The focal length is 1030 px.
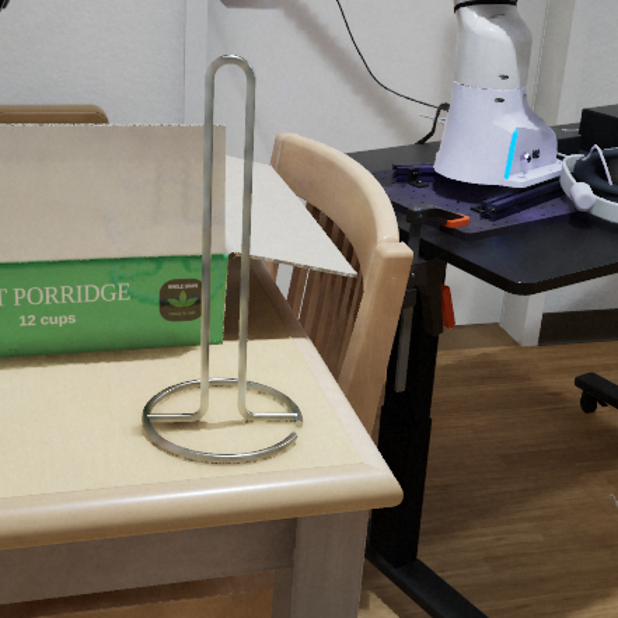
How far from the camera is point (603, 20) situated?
8.364ft

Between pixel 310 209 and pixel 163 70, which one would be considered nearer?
pixel 310 209

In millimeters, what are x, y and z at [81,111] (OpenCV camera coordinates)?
(-492, -428, 2218)

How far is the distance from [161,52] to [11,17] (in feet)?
1.073

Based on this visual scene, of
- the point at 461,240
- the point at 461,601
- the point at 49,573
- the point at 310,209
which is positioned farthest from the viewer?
the point at 461,601

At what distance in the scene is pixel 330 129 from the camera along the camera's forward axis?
8.559 ft

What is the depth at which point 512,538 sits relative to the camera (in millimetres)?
2055

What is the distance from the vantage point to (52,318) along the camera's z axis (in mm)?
953

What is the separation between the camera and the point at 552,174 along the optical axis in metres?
1.589

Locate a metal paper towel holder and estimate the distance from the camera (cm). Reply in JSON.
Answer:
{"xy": [206, 328], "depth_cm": 83.6}

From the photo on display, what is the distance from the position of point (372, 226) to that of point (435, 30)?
5.309 feet

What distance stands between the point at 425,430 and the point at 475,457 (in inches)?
25.77

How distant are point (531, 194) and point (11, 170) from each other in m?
0.901

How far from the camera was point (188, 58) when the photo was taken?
7.543 feet

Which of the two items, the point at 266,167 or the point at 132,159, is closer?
the point at 132,159

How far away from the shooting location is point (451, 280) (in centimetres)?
289.2

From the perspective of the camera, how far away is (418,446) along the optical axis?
1.716m

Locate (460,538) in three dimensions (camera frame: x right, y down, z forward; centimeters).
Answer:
(29.9, 45.4, 204.4)
